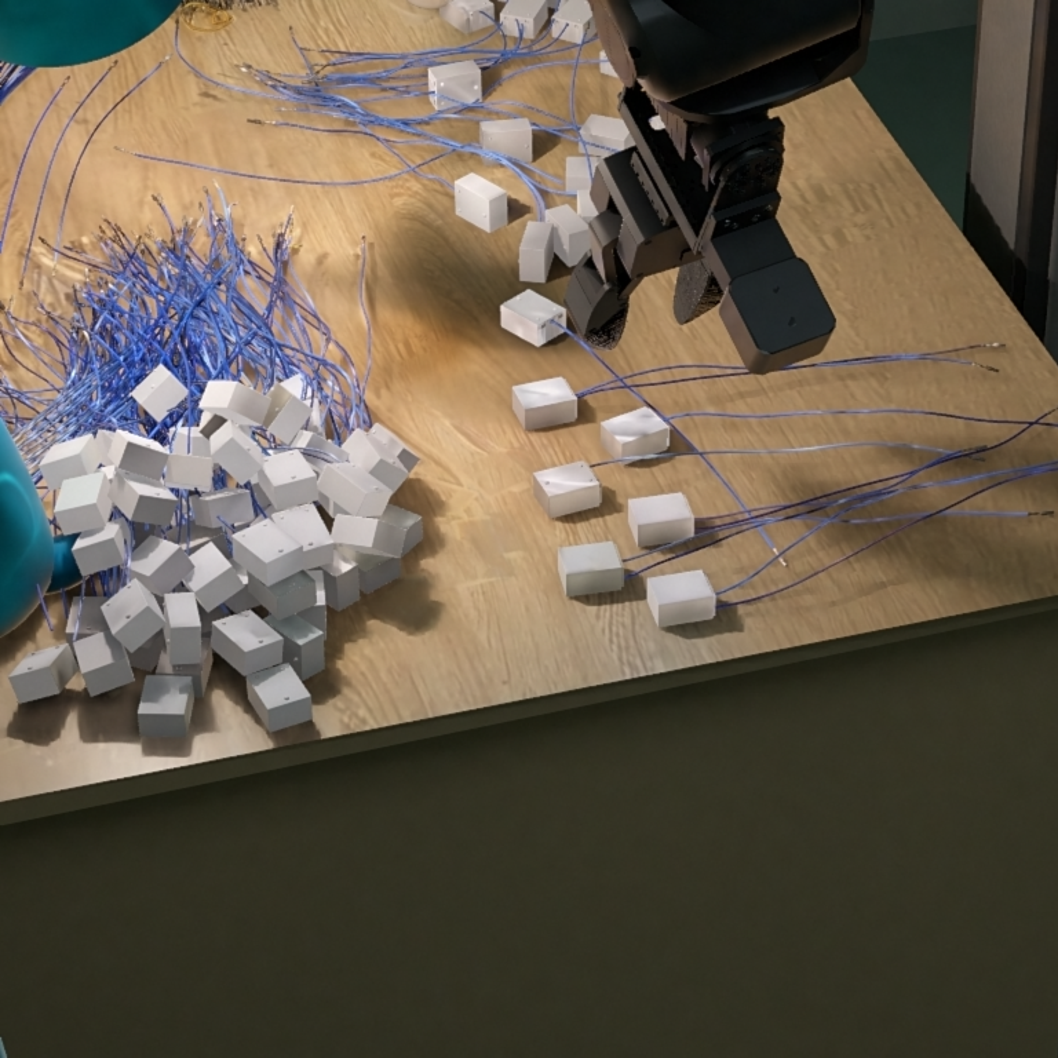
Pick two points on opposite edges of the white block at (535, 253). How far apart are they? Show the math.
Real size ≈ 4.0 cm
Endpoints: (533, 282), (539, 222)
Apparent size = sqrt((539 - 533)^2 + (282 - 222)^2) = 60 px
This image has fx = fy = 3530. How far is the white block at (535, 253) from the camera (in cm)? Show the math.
Depth = focal length * real size / apparent size = 3530 * 4.0 / 60 = 235.3 cm
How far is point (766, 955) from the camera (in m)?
2.133
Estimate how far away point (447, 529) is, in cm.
202.6
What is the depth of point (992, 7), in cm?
229.0
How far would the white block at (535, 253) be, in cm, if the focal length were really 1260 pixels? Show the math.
Depth = focal length * real size / apparent size = 1260 * 4.0 / 60 = 84.0 cm
